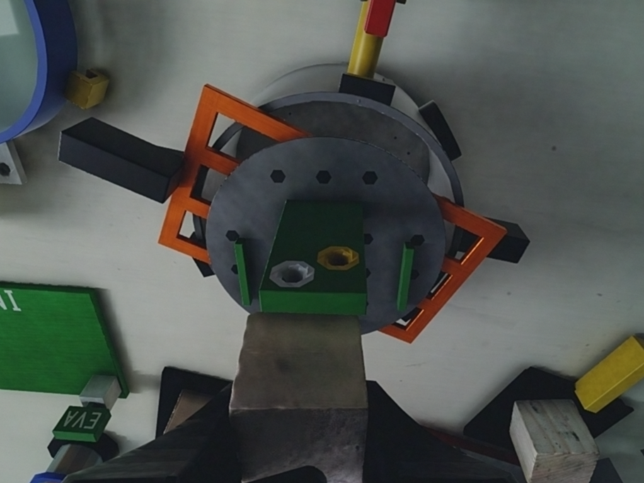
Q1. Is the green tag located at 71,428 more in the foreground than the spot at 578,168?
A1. Nope.

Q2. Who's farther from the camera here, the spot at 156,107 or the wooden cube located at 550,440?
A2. The wooden cube located at 550,440.

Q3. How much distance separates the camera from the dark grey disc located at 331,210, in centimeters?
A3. 17.0 cm.

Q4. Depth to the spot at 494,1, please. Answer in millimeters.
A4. 206 mm.

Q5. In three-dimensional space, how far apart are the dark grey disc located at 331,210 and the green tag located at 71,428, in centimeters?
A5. 31.5 cm.

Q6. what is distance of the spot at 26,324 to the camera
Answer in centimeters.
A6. 34.1 cm.

